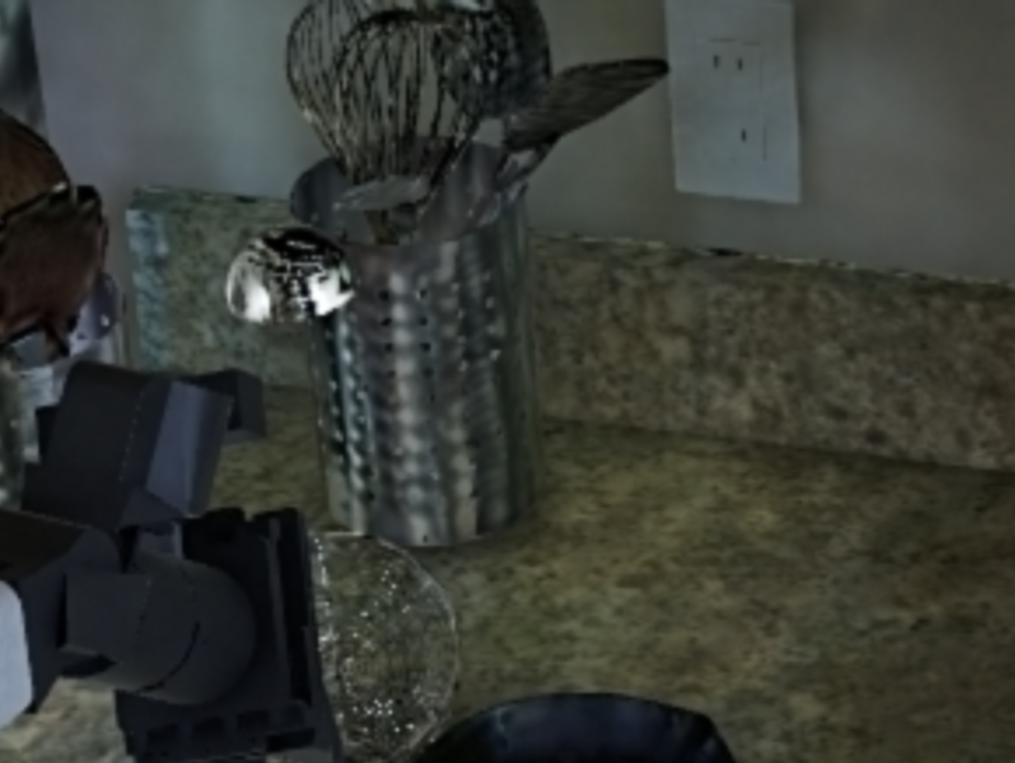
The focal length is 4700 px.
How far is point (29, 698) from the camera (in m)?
1.731
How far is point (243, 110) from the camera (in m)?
2.530
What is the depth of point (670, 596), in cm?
236.9
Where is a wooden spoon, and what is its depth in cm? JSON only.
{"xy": [61, 260], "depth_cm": 225.7}
